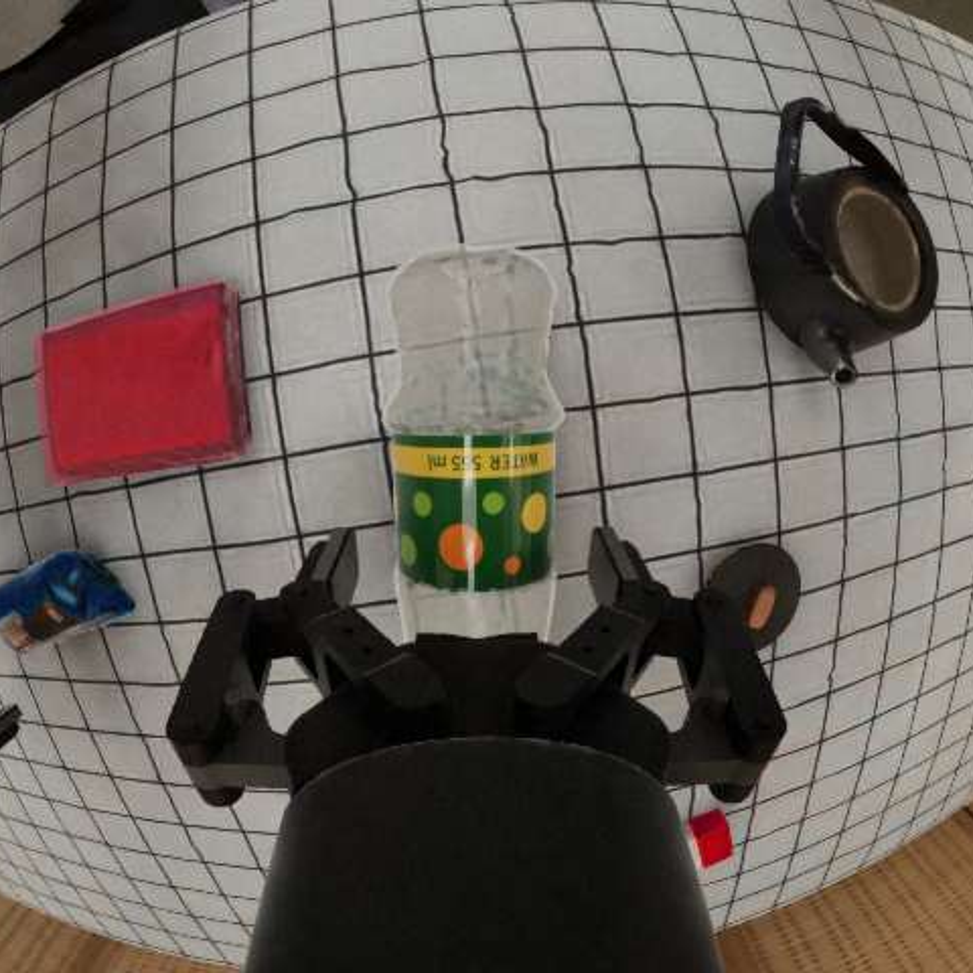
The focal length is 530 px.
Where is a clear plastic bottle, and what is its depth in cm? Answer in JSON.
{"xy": [485, 422], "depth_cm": 16.5}
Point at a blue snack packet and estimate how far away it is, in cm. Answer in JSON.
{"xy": [86, 603], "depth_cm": 22.3}
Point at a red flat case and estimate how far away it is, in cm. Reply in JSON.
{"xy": [191, 386], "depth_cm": 21.6}
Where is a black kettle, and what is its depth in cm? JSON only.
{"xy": [862, 250], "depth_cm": 21.5}
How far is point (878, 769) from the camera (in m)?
0.27
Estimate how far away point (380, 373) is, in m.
0.23
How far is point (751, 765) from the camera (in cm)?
9.4
